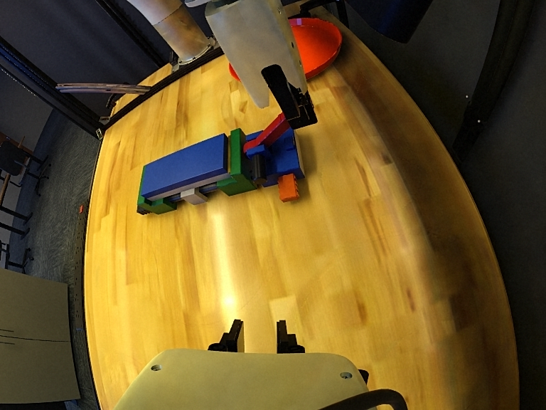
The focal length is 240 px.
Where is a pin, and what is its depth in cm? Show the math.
Pixel: (257, 164)
Opposite edges: (258, 154), (260, 184)
Size in the image = √((260 − 258)² + (184 − 154)²) = 30 px
Real size ≈ 3.9 cm
Depth = focal length × real size / size in the image = 240 × 3.9 / 30 = 31.2 cm
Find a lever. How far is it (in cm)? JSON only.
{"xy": [276, 129], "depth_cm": 28.1}
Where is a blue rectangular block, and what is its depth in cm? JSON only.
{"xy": [163, 170], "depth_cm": 34.7}
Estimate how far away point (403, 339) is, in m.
0.22
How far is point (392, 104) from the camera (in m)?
0.32
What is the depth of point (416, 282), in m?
0.24
